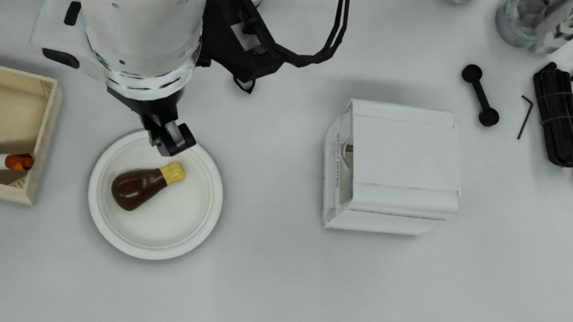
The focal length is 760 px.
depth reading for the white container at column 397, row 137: 0.796 metres
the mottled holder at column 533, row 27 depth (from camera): 1.008 metres
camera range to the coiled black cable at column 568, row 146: 0.945 metres
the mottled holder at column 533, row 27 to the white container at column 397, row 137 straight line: 0.335 metres
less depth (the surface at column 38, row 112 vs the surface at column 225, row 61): the surface at column 225, row 61
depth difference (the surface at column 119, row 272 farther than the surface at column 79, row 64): 0.250 metres
